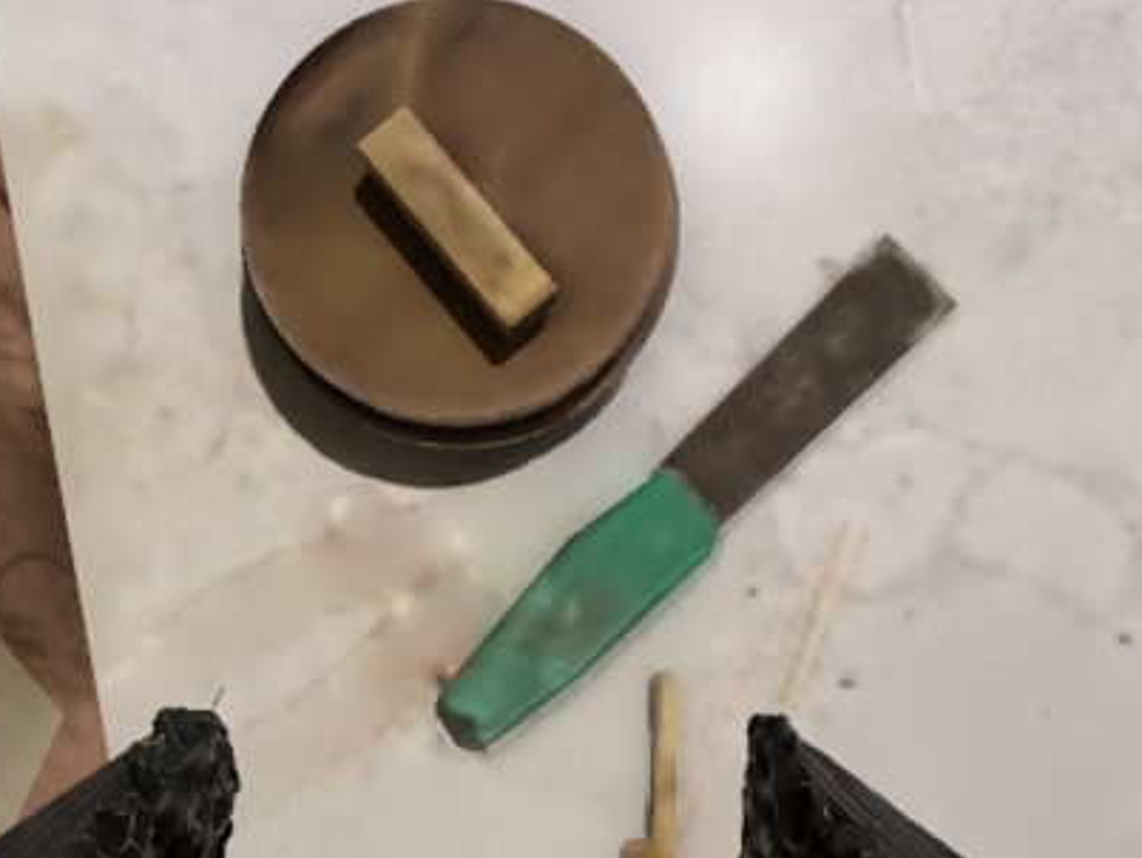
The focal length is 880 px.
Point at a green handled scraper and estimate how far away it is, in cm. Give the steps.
Pixel: (566, 617)
Endpoints: (454, 723), (926, 272)
Span in the image = sqrt((926 - 454)**2 + (723 - 272)**2) = 653 px
Physical span ~ 18.0 cm
Distance = focal length * physical span / span in the image = 880 * 18.0 / 653 = 24.3 cm
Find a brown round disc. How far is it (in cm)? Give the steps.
Pixel: (450, 316)
Endpoints: (242, 221), (678, 221)
Span in the image = 678 - 242 = 436 px
Physical span ~ 10.8 cm
Distance = focal length * physical span / span in the image = 880 * 10.8 / 436 = 21.8 cm
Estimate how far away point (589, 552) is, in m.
0.234
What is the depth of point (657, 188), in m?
0.217
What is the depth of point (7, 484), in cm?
40.7
